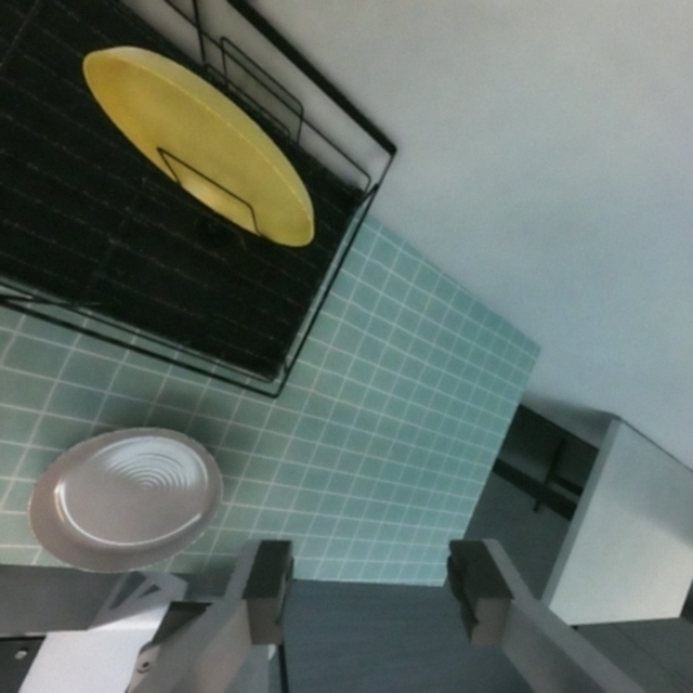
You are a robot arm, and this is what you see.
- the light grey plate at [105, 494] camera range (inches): 11.6
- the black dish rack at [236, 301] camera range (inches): 12.9
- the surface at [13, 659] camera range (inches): 15.3
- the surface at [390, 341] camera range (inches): 17.3
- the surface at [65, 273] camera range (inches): 10.4
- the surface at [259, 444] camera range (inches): 14.7
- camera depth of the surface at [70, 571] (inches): 18.7
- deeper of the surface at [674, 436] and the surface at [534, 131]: surface at [674, 436]
